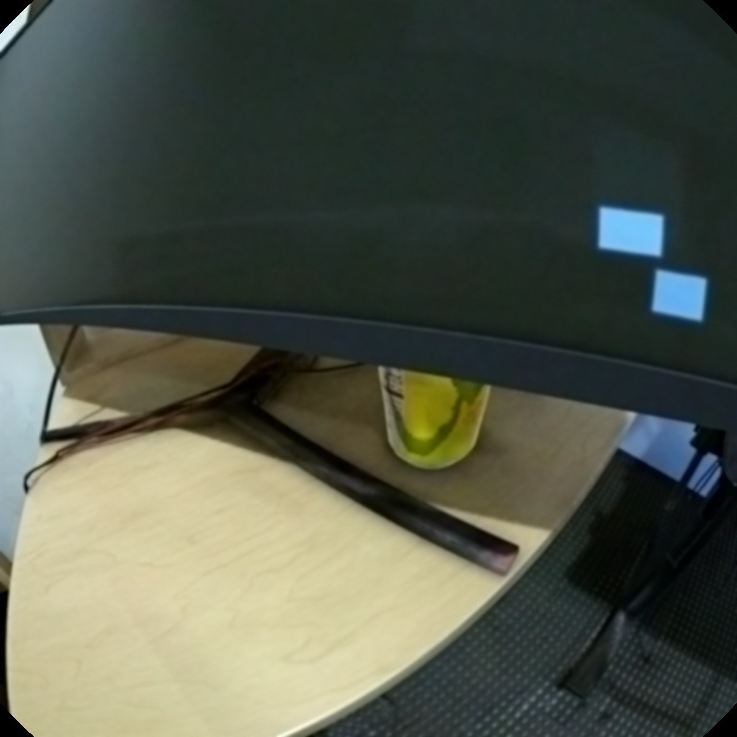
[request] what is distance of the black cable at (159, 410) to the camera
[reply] 30.5 centimeters
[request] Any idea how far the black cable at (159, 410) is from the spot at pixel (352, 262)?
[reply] 29.8 centimeters
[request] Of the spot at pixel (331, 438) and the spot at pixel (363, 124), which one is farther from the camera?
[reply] the spot at pixel (331, 438)
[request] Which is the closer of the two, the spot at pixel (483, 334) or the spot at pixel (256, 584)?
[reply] the spot at pixel (483, 334)
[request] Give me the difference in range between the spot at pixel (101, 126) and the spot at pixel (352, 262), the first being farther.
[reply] 2.5 centimeters
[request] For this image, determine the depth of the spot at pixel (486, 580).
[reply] 15.6 centimeters
